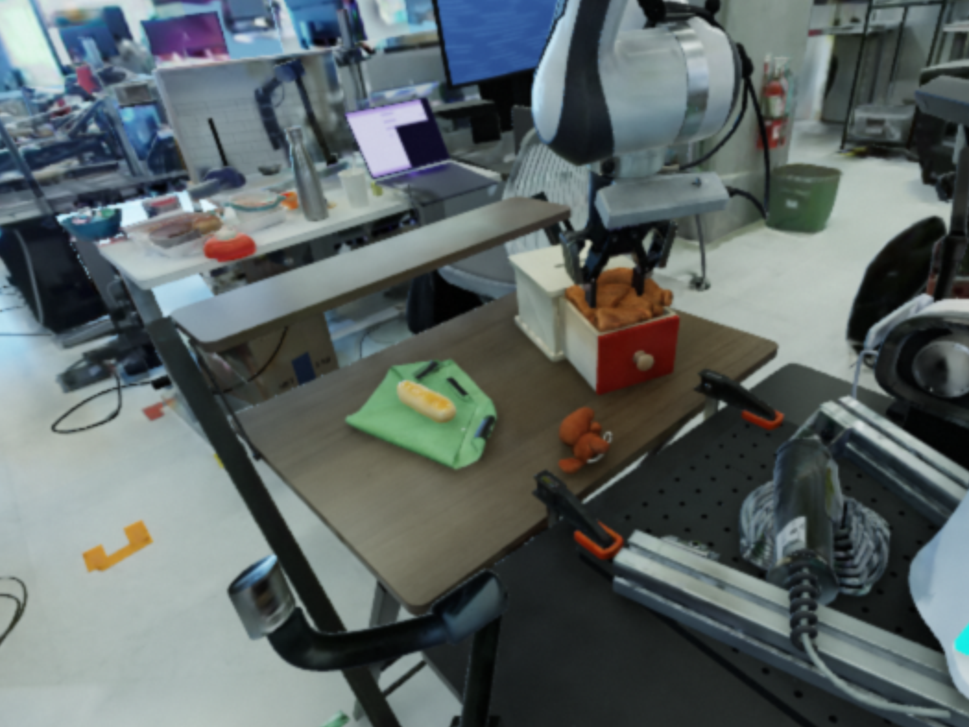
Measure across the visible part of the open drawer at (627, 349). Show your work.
Actual size ≈ 16.1 cm
Endpoints: (559, 342), (675, 355)
Size in the image = √((675 - 559)² + (355 - 342)²) = 117 px
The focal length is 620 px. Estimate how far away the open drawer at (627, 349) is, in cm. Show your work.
Distance = focal length × actual size / size in the image = 620 × 16.1 / 117 = 85.3 cm
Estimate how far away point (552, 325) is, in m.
0.856
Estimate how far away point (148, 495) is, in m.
1.792
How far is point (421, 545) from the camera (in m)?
0.607
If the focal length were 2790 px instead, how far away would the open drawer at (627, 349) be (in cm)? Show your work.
Distance = focal length × actual size / size in the image = 2790 × 16.1 / 117 = 383.9 cm
